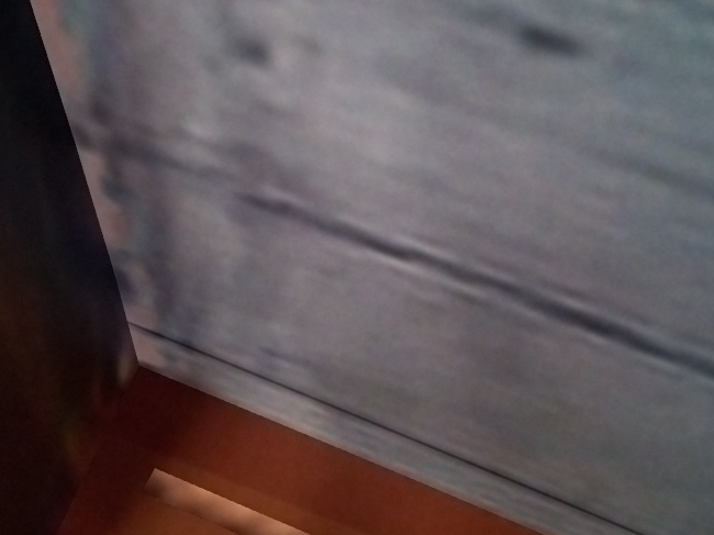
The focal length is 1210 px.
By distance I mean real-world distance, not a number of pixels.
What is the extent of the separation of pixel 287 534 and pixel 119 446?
0.032 m

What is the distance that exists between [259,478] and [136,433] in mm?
22

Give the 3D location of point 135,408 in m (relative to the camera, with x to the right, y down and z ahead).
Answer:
(-0.038, 0.024, 0.205)

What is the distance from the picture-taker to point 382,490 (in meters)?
0.199

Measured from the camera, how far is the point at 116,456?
201 mm

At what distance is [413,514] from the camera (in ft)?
0.647

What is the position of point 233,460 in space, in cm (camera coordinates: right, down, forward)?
(-2.1, 3.2, 20.1)

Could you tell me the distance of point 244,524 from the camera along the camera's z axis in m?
0.196

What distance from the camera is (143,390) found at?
0.679ft

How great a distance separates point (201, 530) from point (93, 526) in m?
0.018

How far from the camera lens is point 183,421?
8.04 inches

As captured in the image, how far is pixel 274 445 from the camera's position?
0.203 meters

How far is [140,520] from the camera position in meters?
0.195

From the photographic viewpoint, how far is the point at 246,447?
0.202 m

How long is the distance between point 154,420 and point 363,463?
1.42 inches

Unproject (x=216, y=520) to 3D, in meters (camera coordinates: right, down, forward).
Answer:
(-0.023, 0.041, 0.196)

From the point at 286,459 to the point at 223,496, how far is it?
0.012 meters
